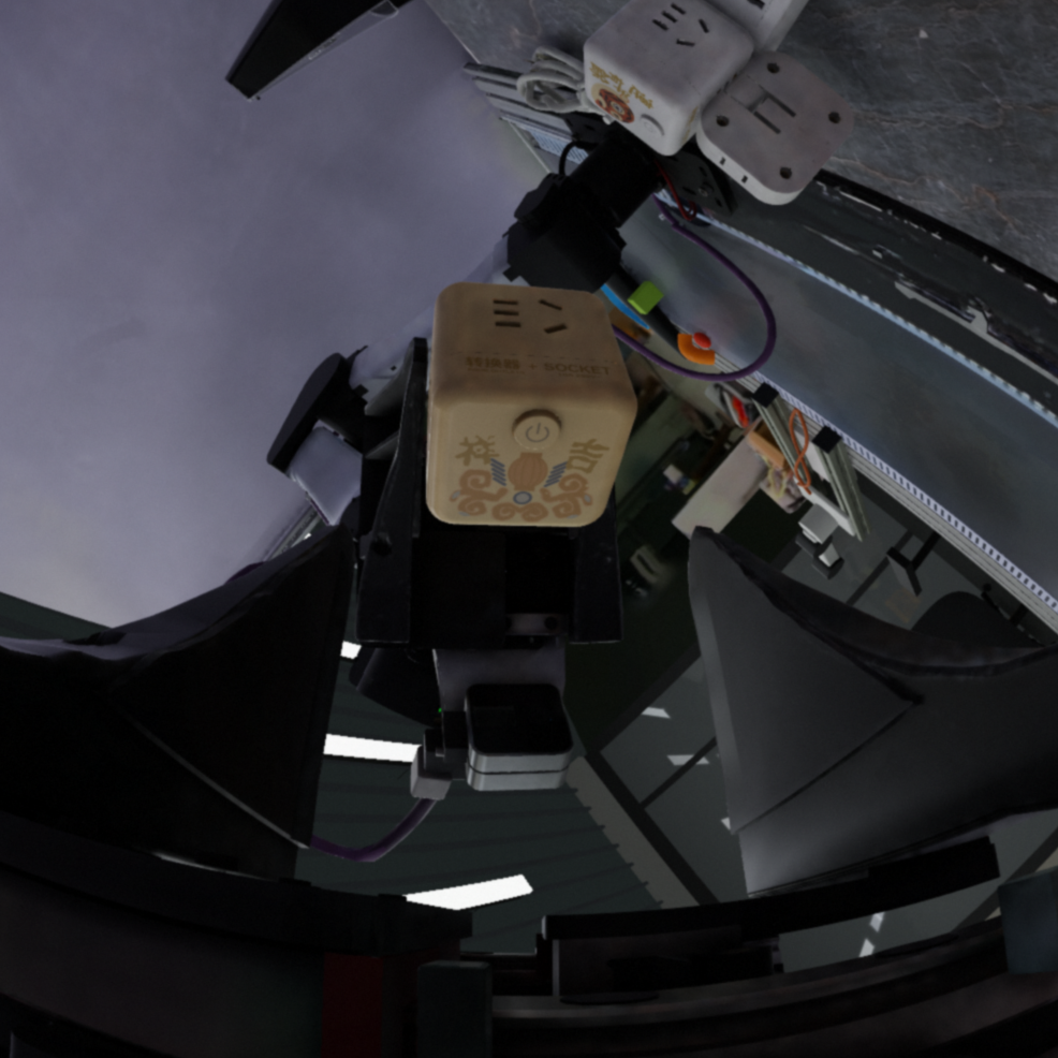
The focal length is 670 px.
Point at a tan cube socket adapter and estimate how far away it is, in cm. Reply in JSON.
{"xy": [493, 413], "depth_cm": 17.8}
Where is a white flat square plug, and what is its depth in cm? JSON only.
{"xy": [765, 159], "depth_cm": 26.4}
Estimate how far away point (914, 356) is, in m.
0.461
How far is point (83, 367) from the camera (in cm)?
65.6
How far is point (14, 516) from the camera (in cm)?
68.7
